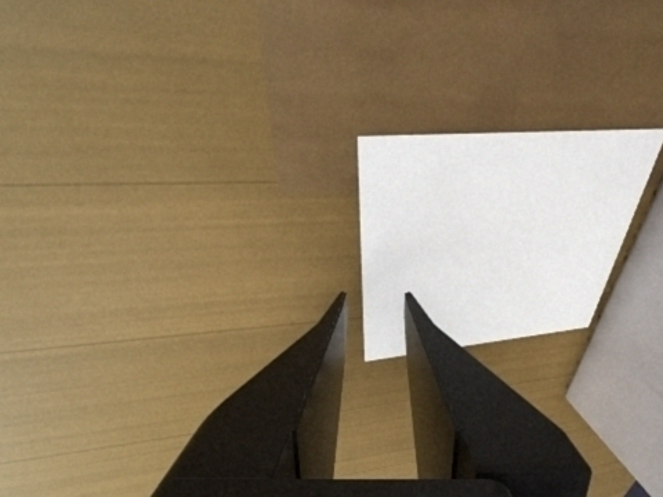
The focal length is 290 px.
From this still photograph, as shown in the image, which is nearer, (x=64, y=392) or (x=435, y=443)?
(x=435, y=443)

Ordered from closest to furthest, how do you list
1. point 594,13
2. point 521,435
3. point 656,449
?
point 521,435
point 594,13
point 656,449

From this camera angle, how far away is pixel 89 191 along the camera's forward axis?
115 mm

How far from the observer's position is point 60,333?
0.14 metres

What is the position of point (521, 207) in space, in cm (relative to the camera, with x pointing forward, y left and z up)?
(12.0, -8.8, 1.9)

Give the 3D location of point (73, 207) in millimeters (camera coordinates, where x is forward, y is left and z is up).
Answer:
(117, 88, 14)

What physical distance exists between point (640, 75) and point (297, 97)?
0.454 ft

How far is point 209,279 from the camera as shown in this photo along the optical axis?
13.2 centimetres

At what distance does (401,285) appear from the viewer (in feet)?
0.44

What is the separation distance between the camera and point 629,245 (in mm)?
134

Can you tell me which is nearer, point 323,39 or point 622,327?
point 323,39

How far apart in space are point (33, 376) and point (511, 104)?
0.23m

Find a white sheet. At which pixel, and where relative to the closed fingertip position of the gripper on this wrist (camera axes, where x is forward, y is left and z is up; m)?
(444, 220), offset (-0.003, -0.030, 0.037)

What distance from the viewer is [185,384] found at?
15.7cm

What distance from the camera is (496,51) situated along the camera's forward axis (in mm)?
97

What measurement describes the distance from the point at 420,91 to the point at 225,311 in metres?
0.12

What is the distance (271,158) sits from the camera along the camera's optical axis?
11.1 cm
